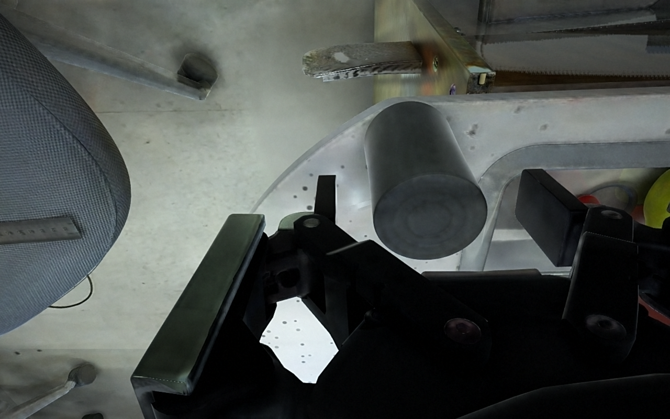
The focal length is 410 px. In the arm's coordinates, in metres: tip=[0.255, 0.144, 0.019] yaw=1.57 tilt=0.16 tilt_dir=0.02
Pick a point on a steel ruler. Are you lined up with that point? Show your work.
Steel ruler: pixel (31, 230)
Where the gripper would land: (410, 138)
Error right in the picture ≈ -0.306 m
Error up in the picture ≈ -0.125 m
Picture right, in the arm's axes = (cos(yaw), sin(yaw)) = (cos(1.57), sin(1.57)) = (0.001, 1.000)
Picture up, in the arm's axes = (-sin(yaw), cos(yaw)) = (-1.000, 0.001)
Move = error right × picture right + error up × picture up = -0.306 × (0.001, 1.000) + (-0.125) × (-1.000, 0.001) = (0.125, -0.306) m
New position = tip + move = (0.255, 0.144) + (0.125, -0.306) = (0.380, -0.162) m
Length of the move = √(0.125² + (-0.306)²) = 0.331 m
Lined up (within 0.02 m)? 0.331 ≥ 0.02, so no
